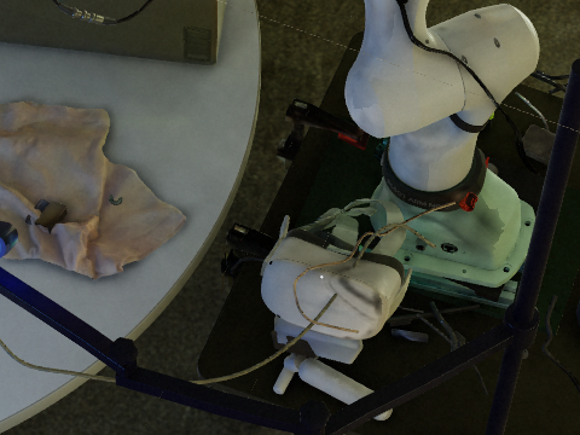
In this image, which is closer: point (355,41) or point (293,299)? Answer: point (293,299)
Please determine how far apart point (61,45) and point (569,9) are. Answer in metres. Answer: 1.31 m
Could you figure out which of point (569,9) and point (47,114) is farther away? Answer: point (569,9)
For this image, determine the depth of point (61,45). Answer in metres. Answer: 3.27 m
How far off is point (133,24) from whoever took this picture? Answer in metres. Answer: 3.22 m
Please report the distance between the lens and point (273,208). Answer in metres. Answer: 3.12 m
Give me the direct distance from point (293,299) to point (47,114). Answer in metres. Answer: 0.58 m
